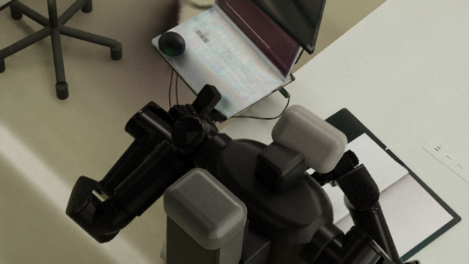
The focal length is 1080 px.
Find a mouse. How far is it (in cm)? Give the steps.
Location: (171, 45)
Edges: (158, 44), (185, 44)
Size in the image = 185 - 158 = 27 px
Physical size ≈ 7.9 cm
Depth = focal length · physical size / size in the image = 1080 · 7.9 / 27 = 316.0 cm
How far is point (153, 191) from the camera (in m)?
2.427
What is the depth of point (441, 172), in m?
3.129
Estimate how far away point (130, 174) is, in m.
2.543
